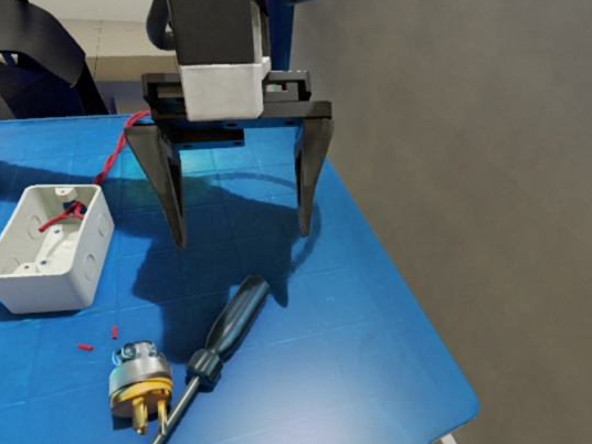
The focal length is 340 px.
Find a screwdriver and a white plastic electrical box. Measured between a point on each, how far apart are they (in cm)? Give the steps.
Screwdriver: pixel (246, 310), depth: about 25.9 cm
White plastic electrical box: pixel (69, 279), depth: about 24.1 cm
Offset in the image plane: about 12.5 cm
Depth offset = 25.9 - 24.1 = 1.8 cm
Straight-line distance = sqrt(offset in the image plane^2 + depth offset^2) = sqrt(12.5^2 + 1.8^2) = 12.6 cm
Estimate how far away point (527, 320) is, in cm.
44.7
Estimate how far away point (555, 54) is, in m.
0.365
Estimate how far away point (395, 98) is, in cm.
62.4
